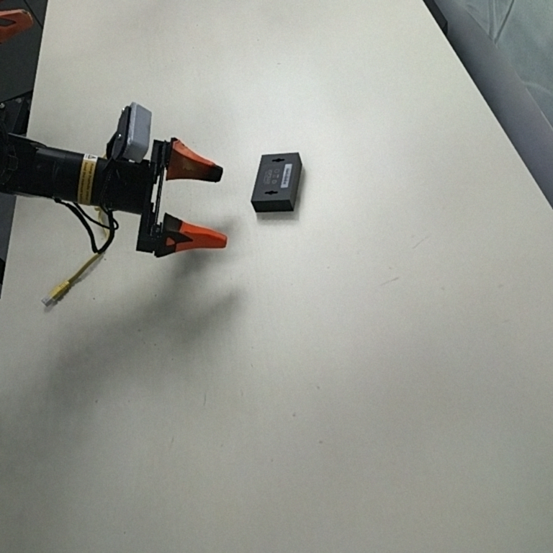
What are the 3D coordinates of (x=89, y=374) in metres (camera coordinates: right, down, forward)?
(-0.219, 0.115, 0.660)

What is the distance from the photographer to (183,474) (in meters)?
0.564

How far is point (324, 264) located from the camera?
2.172ft

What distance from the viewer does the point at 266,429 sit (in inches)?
22.35

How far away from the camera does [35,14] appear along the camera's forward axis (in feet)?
7.204

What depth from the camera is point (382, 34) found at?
876 mm

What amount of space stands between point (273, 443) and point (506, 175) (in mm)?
411

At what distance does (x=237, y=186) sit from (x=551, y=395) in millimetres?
460

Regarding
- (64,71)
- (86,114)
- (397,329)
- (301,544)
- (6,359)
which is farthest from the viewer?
(64,71)

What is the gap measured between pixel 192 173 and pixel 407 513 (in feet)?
1.508

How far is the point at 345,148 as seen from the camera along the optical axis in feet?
2.489

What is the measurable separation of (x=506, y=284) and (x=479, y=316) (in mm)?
48

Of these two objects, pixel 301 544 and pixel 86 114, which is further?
pixel 86 114

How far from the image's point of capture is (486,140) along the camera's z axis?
70.4cm

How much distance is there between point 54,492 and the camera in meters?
0.588

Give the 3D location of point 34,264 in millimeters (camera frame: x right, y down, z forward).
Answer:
(-339, -17, 787)

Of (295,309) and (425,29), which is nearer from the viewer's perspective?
(295,309)
